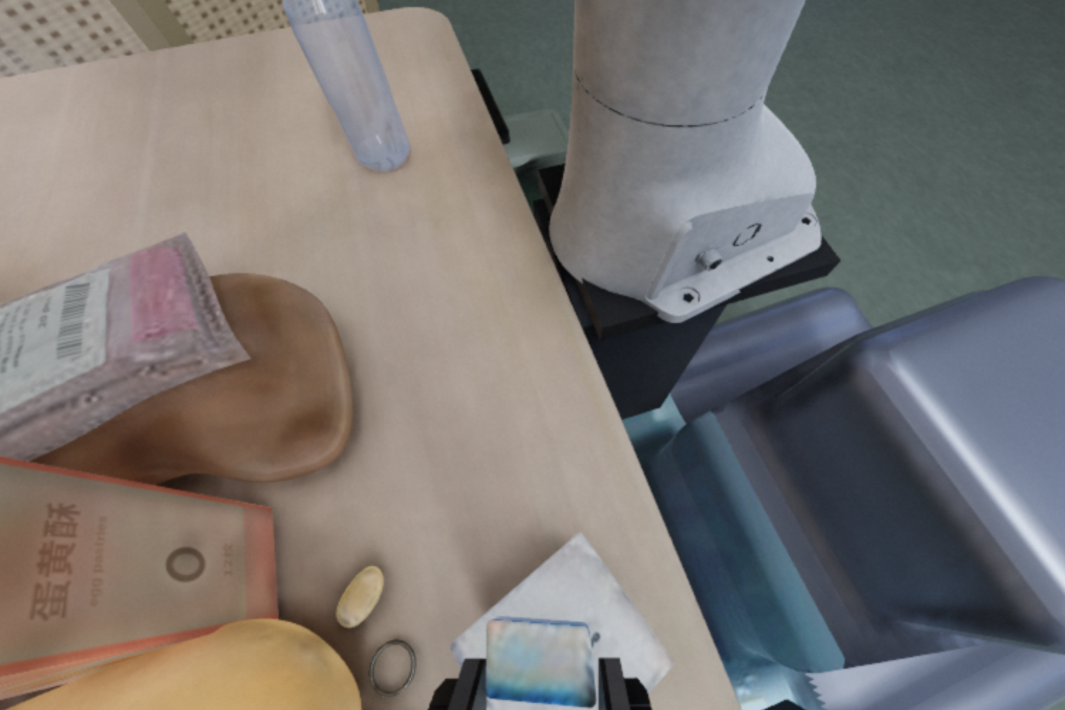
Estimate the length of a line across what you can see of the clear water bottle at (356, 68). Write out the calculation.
Actual span ≈ 5.1 cm
Opposite edges: (319, 85), (379, 59)
Apparent span = √((379 − 319)² + (85 − 59)²) = 65 px
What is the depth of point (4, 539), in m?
0.138
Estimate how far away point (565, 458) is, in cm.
29.6
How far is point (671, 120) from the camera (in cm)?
21.9
